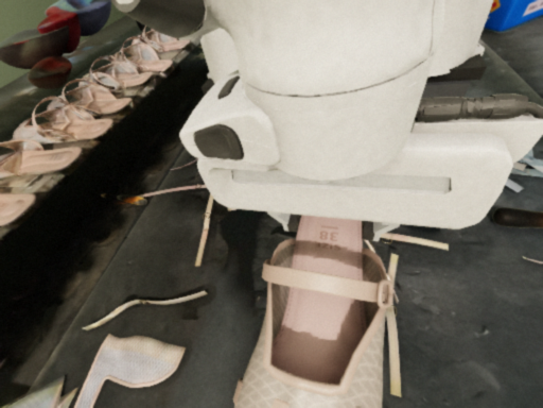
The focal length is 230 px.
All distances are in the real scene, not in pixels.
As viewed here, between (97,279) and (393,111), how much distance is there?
65.9cm

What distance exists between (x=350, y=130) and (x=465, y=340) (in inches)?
16.32

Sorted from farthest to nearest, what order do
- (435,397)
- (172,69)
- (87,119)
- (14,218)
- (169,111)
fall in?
(169,111) > (172,69) > (87,119) > (14,218) > (435,397)

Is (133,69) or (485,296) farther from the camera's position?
(133,69)

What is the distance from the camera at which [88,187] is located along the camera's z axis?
0.755m

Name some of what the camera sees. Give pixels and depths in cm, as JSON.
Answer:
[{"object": "finished pink sandal", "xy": [95, 104], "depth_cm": 57.4}, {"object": "orange glue brush", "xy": [138, 201], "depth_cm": 63.9}, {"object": "buckle strap", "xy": [392, 324], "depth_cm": 36.1}]

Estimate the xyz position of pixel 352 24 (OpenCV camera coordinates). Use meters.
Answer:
(0.024, -0.054, 0.070)

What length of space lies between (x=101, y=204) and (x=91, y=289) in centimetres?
27.6

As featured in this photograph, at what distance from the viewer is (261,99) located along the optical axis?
99 millimetres

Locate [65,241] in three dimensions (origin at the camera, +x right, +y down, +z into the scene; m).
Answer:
(-0.554, 0.101, 0.625)

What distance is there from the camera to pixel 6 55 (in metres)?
1.089

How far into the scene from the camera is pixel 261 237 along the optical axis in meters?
0.509

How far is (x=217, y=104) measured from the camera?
130 millimetres

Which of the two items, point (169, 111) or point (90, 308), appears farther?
point (169, 111)

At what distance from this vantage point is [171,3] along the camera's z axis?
92mm

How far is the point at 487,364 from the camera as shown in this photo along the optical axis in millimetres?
317

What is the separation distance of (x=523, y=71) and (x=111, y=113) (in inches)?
44.35

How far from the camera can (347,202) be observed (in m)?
0.169
